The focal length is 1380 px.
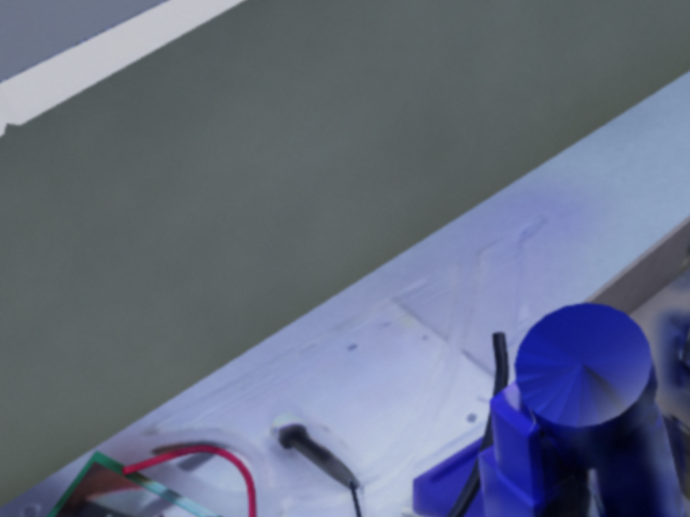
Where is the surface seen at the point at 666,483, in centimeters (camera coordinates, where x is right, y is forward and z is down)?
(14.2, 59.8, 9.9)

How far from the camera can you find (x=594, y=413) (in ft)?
1.686

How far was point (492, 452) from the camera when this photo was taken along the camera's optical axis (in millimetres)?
583

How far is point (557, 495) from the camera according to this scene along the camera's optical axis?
559mm

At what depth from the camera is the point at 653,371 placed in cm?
52.2

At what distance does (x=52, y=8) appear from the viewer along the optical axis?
261 millimetres

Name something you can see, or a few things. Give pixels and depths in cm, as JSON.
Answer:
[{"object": "dark blue cylinder", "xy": [580, 486], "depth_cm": 57.5}]

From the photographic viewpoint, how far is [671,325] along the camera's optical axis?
0.731 meters

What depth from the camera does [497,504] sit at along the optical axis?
1.947ft

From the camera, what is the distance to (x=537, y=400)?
0.524 meters

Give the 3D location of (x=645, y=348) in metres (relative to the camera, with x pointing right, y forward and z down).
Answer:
(0.115, 0.521, 0.034)
